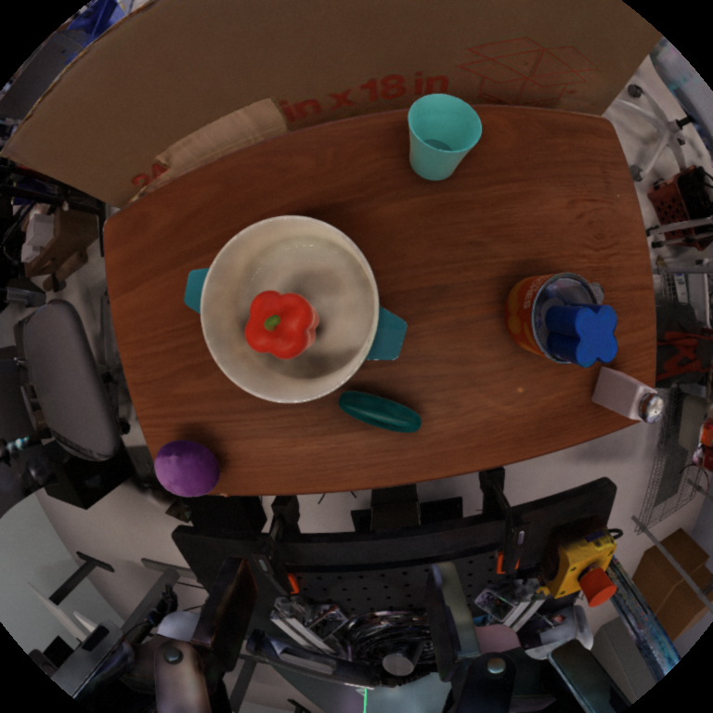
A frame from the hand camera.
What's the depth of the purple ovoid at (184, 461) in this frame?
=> 9.4 in
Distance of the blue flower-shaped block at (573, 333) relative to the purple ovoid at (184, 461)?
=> 12.6 in
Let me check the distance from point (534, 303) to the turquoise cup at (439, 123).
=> 6.0 in
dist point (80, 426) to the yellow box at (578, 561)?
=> 45.2 in
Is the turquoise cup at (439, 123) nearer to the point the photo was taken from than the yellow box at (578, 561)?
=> yes
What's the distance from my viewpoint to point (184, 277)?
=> 10.0 in
